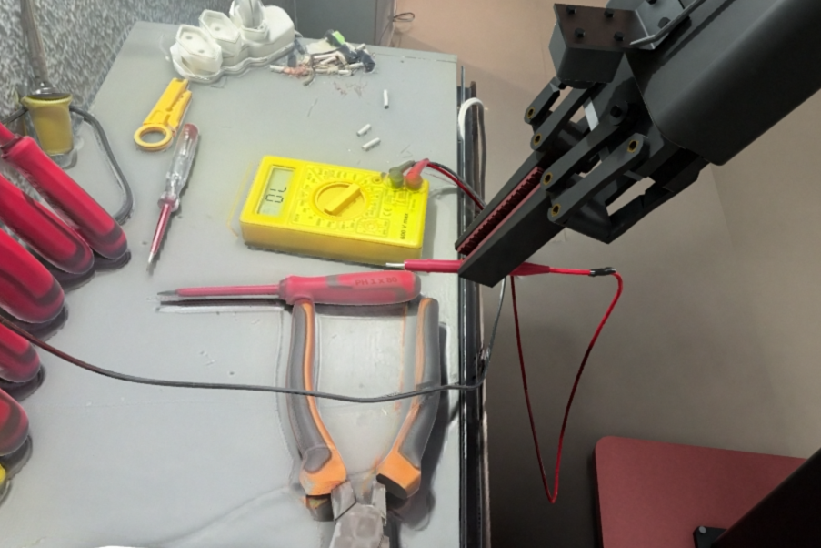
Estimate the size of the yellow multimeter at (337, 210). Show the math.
Actual size ≈ 12.6 cm
Edges: (242, 208), (425, 212)
Apparent size = √((425 − 242)² + (212 − 208)²) = 183 px
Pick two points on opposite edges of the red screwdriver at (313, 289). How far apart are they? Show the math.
Actual size ≈ 15.8 cm
Edges: (172, 295), (420, 286)
Apparent size = √((420 − 172)² + (295 − 286)²) = 248 px
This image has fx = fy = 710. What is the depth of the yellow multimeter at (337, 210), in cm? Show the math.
Distance from the camera = focal length × actual size ÷ apparent size = 710 × 12.6 ÷ 183 = 48.9 cm
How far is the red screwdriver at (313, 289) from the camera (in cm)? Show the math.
Distance from the camera = focal length × actual size ÷ apparent size = 710 × 15.8 ÷ 248 = 45.2 cm
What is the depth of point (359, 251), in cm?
49.2
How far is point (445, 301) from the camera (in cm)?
48.7
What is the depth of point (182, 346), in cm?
44.1
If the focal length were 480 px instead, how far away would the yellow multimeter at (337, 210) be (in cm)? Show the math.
Distance from the camera = focal length × actual size ÷ apparent size = 480 × 12.6 ÷ 183 = 33.0 cm
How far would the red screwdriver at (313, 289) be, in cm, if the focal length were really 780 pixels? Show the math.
Distance from the camera = focal length × actual size ÷ apparent size = 780 × 15.8 ÷ 248 = 49.7 cm
